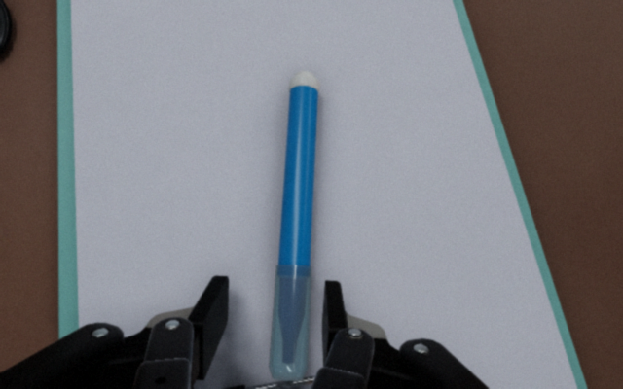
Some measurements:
Robot, how far are your fingertips from pixel (353, 123) (meters)? Leave out the unit.
Answer:
0.095
Across and up/down, how far is pixel (549, 32) from where the TCP is pointing (meters)? Leave out the unit. Use signs: + is right and up.
Answer:
[0.150, 0.121]
How distant is the blue marker located at (293, 242) from the gripper fingertips (meters)? Leave out the unit.
Answer:
0.025
